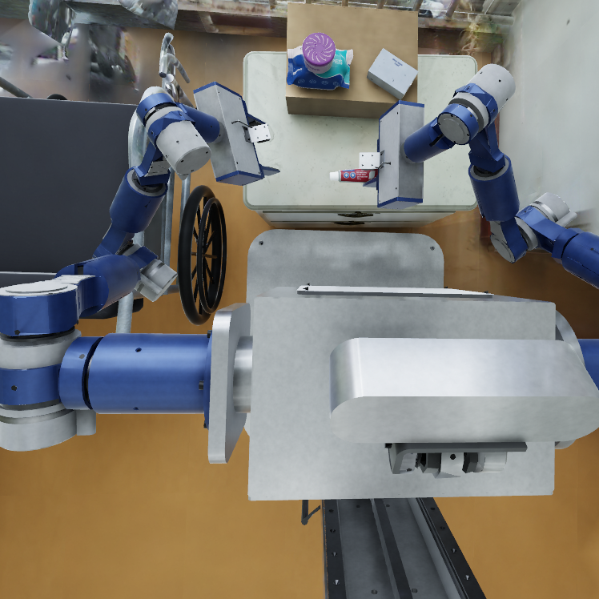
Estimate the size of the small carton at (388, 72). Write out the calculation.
Real size ≈ 8.7 cm
Edge pixels: (374, 62), (409, 86)
Apparent size = √((409 − 374)² + (86 − 62)²) = 42 px
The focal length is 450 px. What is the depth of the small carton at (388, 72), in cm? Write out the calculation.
Depth = focal length × real size ÷ apparent size = 450 × 8.7 ÷ 42 = 93.2 cm
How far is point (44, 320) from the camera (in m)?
0.43
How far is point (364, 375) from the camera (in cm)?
24.0
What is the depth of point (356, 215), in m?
1.11
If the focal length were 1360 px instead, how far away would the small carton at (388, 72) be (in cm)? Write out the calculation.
Depth = focal length × real size ÷ apparent size = 1360 × 8.7 ÷ 42 = 281.7 cm
